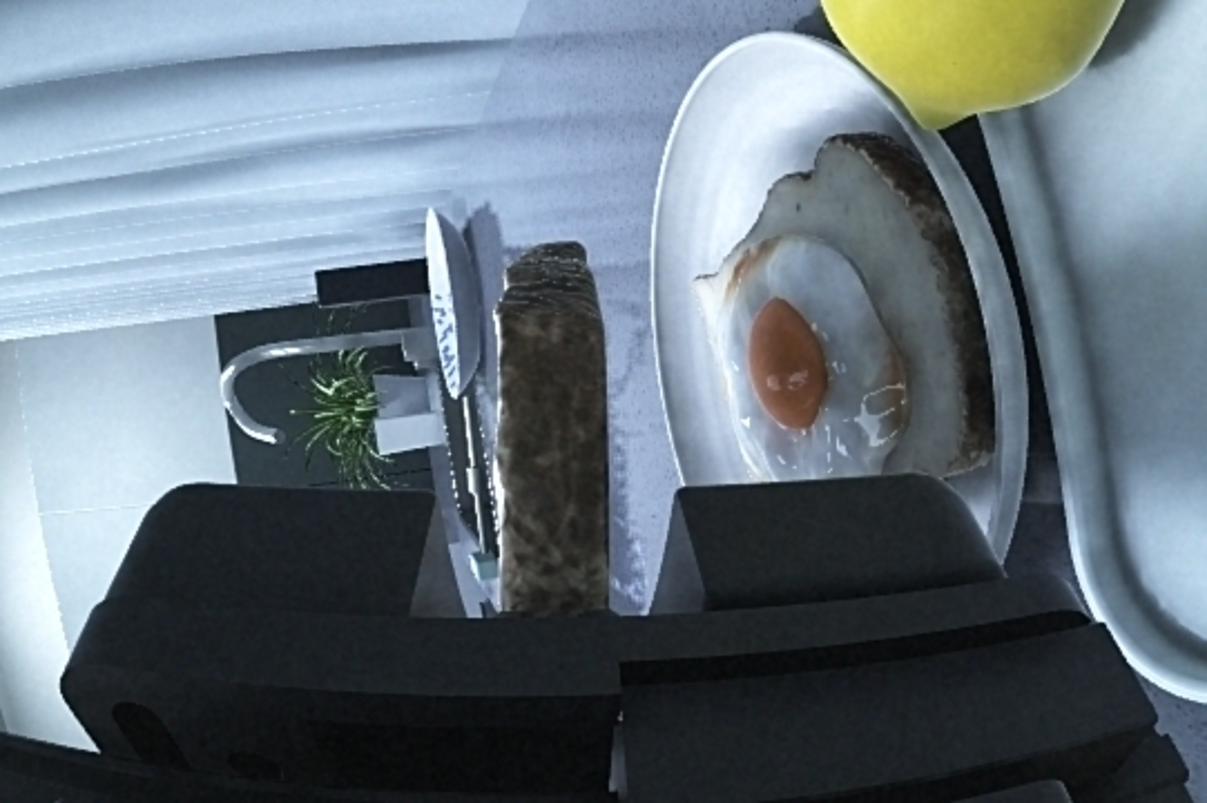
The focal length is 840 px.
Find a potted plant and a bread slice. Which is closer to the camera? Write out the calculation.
Potted plant: at (384, 395), depth ≈ 197.1 cm
Bread slice: at (541, 560), depth ≈ 12.6 cm
Compare the depths: 12.6 < 197.1
Closer: bread slice
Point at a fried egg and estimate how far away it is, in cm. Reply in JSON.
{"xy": [790, 293], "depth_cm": 22.1}
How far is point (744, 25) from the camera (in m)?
0.288
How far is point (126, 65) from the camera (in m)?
0.564
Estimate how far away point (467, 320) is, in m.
0.973
